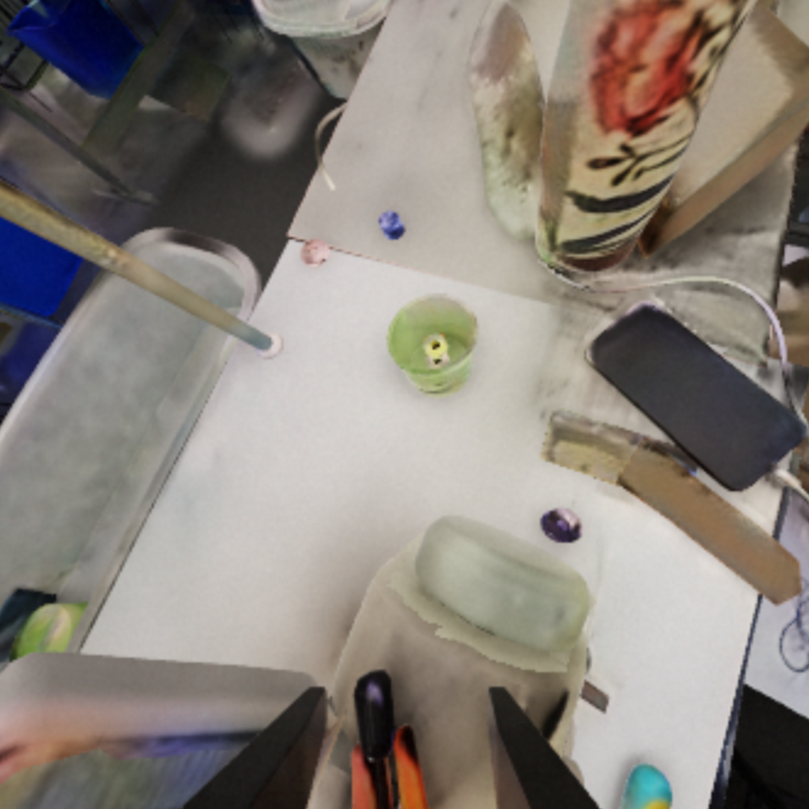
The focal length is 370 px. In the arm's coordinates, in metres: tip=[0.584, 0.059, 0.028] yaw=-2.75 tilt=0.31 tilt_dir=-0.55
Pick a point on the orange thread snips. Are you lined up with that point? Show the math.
Orange thread snips: pixel (377, 807)
Going straight down, the gripper lands at: (433, 653)
Gap right in the picture: about -0.016 m
Gap up in the picture: about -0.040 m
Picture right, in the arm's axes = (cos(yaw), sin(yaw)) = (cos(-2.75), sin(-2.75)) = (-0.924, -0.382)
Picture up, in the arm's axes = (-sin(yaw), cos(yaw)) = (0.382, -0.924)
Move = gap right * picture right + gap up * picture up = -0.016 * (-0.924, -0.382) + (-0.040) * (0.382, -0.924) = (0.000, 0.043) m
Target = tip + move = (0.584, 0.059) + (0.000, 0.043) = (0.584, 0.102) m
Distance to move = sqrt(0.000^2 + 0.043^2) = 0.043 m
Lined up (within 0.02 m)? 0.043 >= 0.02, so no
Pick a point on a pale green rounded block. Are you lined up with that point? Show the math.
Pale green rounded block: pixel (490, 568)
Going straight down, the gripper lands at: (433, 653)
Gap right in the picture: about 0.018 m
Gap up in the picture: about 0.023 m
Picture right, in the arm's axes = (cos(yaw), sin(yaw)) = (cos(-2.75), sin(-2.75)) = (-0.924, -0.382)
Picture up, in the arm's axes = (-sin(yaw), cos(yaw)) = (0.382, -0.924)
Move = gap right * picture right + gap up * picture up = 0.018 * (-0.924, -0.382) + 0.023 * (0.382, -0.924) = (-0.008, -0.028) m
Target = tip + move = (0.584, 0.059) + (-0.008, -0.028) = (0.576, 0.031) m
Distance to move = sqrt((-0.008)^2 + (-0.028)^2) = 0.029 m
Lined up (within 0.02 m)? 0.029 >= 0.02, so no
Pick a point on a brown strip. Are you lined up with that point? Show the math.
Brown strip: pixel (683, 497)
Going straight down, the gripper lands at: (433, 653)
Gap right in the picture: about 0.167 m
Gap up in the picture: about 0.045 m
Picture right, in the arm's axes = (cos(yaw), sin(yaw)) = (cos(-2.75), sin(-2.75)) = (-0.924, -0.382)
Picture up, in the arm's axes = (-sin(yaw), cos(yaw)) = (0.382, -0.924)
Move = gap right * picture right + gap up * picture up = 0.167 * (-0.924, -0.382) + 0.045 * (0.382, -0.924) = (-0.137, -0.105) m
Target = tip + move = (0.584, 0.059) + (-0.137, -0.105) = (0.447, -0.046) m
Distance to move = sqrt((-0.137)^2 + (-0.105)^2) = 0.173 m
Lined up (within 0.02 m)? 0.173 >= 0.02, so no
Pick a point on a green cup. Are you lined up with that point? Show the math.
Green cup: pixel (455, 328)
Going straight down, the gripper lands at: (433, 653)
Gap right in the picture: about -0.016 m, after correcting for the viewing angle (in raw pixels, the point is right of the landing spot)
Gap up in the picture: about 0.201 m
Picture right, in the arm's axes = (cos(yaw), sin(yaw)) = (cos(-2.75), sin(-2.75)) = (-0.924, -0.382)
Picture up, in the arm's axes = (-sin(yaw), cos(yaw)) = (0.382, -0.924)
Move = gap right * picture right + gap up * picture up = -0.016 * (-0.924, -0.382) + 0.201 * (0.382, -0.924) = (0.092, -0.180) m
Target = tip + move = (0.584, 0.059) + (0.092, -0.180) = (0.676, -0.121) m
Distance to move = sqrt(0.092^2 + (-0.180)^2) = 0.202 m
Lined up (within 0.02 m)? 0.202 >= 0.02, so no
